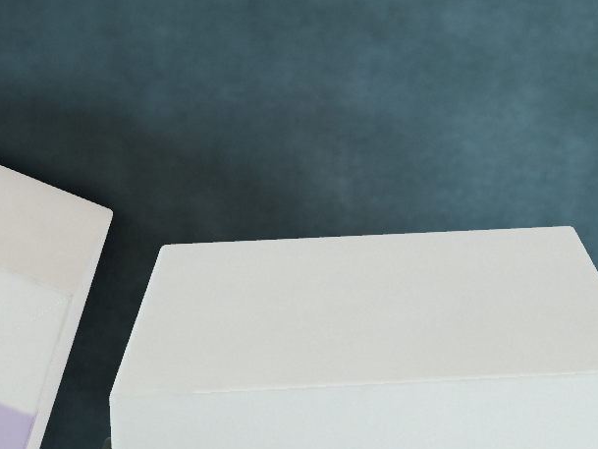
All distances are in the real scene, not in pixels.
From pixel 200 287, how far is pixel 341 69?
0.085 metres

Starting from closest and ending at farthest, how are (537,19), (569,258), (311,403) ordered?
1. (311,403)
2. (569,258)
3. (537,19)

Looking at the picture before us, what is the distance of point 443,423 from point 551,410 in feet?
0.037

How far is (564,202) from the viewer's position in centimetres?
21.3

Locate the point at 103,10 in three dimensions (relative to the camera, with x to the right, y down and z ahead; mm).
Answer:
(-37, -41, 199)

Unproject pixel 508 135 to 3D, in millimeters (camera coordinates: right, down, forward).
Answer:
(42, -18, 207)

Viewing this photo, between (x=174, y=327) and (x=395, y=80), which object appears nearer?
(x=174, y=327)

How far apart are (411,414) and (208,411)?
21mm

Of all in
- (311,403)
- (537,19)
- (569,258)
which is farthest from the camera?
(537,19)

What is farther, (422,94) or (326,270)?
(422,94)

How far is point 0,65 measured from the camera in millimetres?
204

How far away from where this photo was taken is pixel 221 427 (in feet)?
0.357

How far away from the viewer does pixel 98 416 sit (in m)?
0.236

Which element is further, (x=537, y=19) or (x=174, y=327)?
(x=537, y=19)

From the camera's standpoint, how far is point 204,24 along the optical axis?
0.200 metres

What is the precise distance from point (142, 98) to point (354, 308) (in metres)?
0.099

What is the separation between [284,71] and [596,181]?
0.068 m

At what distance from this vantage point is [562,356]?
0.109 meters

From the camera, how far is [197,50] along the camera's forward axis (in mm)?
202

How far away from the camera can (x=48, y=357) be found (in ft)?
0.609

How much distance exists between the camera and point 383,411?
0.108 metres

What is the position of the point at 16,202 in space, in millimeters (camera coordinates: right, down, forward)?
(-54, -4, 200)
